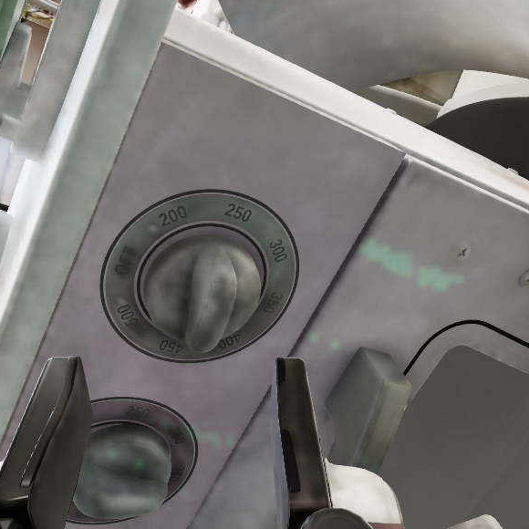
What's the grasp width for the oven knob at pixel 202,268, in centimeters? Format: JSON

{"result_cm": 3.4}

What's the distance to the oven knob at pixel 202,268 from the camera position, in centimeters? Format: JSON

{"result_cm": 15.0}

